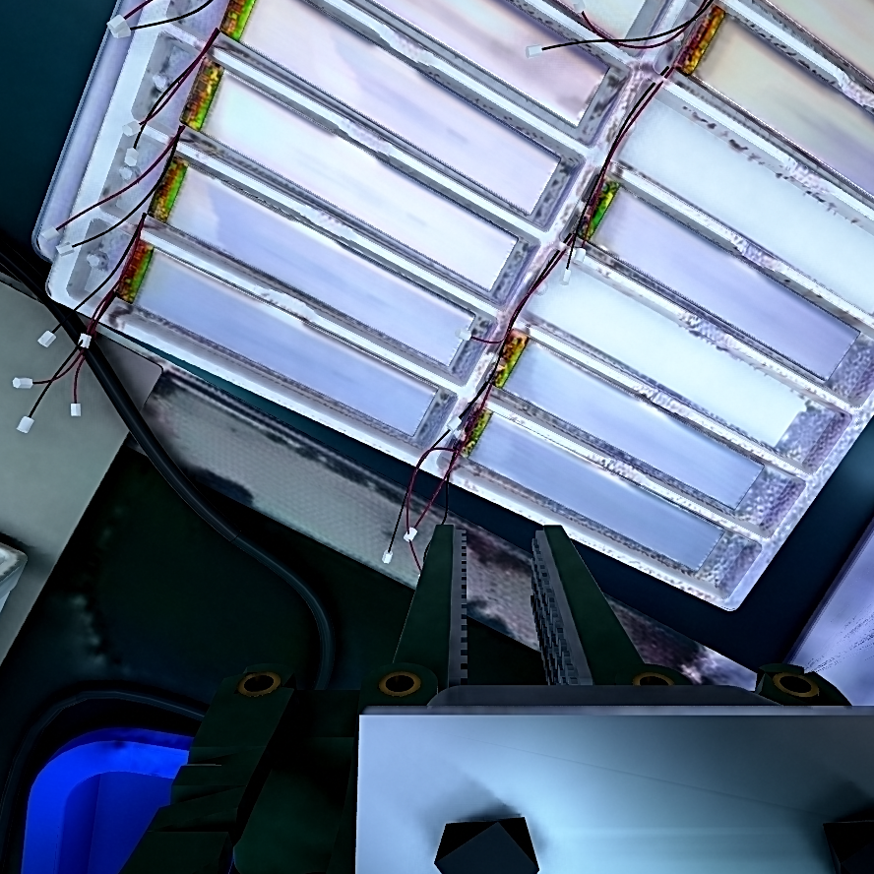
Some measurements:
In this picture, the black power cable @ column 96, row 355 is left of the gripper or right?
(a) right
(b) left
-> b
In this picture, pixel column 836, row 448 is left of the gripper or right?
(a) left
(b) right
-> b
In gripper-forward terms, how far away is the black power cable @ column 96, row 355 from the tips?
(a) 11 centimeters
(b) 22 centimeters
-> a
Pixel column 836, row 448: how far in front of the fingers, along the direction the hand points?
(a) 21 centimeters
(b) 12 centimeters
-> b
